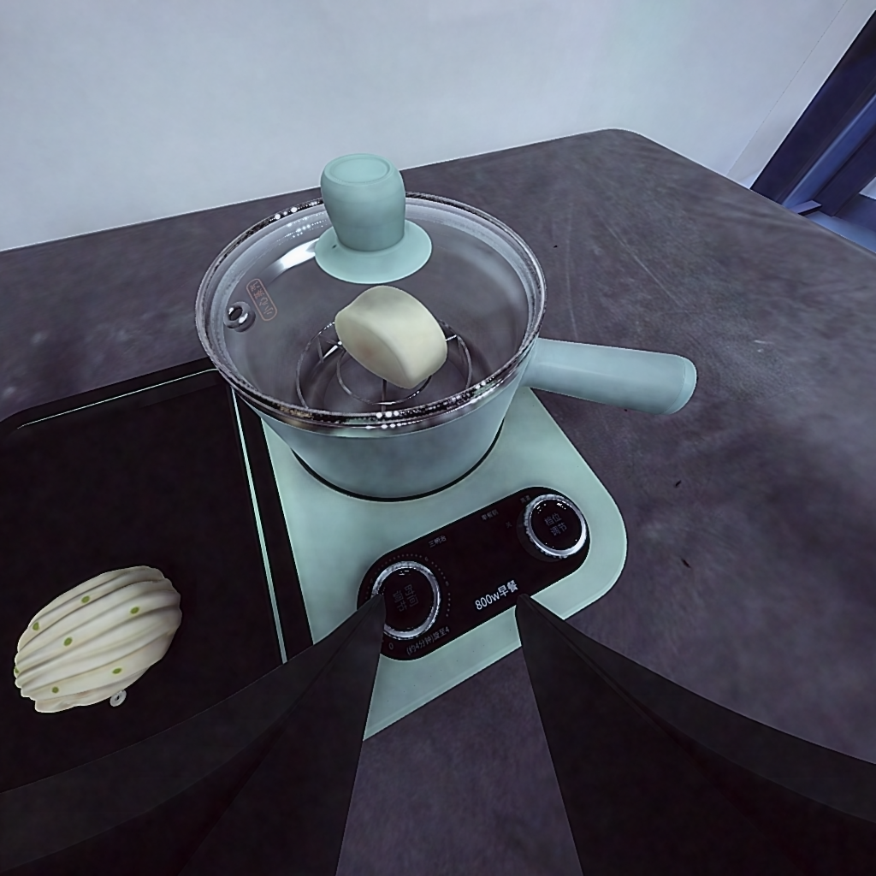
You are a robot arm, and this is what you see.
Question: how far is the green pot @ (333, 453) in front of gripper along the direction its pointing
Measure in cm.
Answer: 4.5 cm

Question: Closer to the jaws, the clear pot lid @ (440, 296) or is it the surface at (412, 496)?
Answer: The surface at (412, 496)

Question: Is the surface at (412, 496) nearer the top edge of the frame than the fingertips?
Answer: Yes

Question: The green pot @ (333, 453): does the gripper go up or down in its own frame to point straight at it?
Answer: Up

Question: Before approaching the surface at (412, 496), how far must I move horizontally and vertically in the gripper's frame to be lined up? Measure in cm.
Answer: Left: 2.0 cm; down: 1.9 cm

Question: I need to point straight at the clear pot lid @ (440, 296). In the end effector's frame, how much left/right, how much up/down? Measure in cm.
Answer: Left: 0.4 cm; up: 9.4 cm

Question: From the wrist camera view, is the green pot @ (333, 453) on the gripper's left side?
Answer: Yes

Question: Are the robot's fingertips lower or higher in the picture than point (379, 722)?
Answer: Higher

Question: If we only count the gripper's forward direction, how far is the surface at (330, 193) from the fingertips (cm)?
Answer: 6.6 cm

